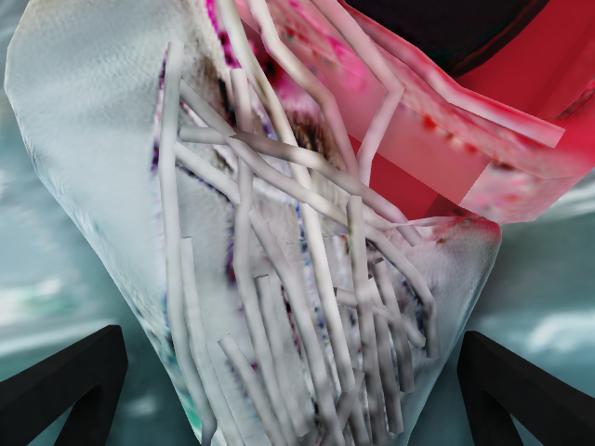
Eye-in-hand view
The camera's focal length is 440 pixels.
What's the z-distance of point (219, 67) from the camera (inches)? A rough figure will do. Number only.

4

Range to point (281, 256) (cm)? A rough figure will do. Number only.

9

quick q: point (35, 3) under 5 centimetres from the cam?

no

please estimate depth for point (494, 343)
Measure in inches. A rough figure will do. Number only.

4

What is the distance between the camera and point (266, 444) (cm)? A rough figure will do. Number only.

9

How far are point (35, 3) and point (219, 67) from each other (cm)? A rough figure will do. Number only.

4

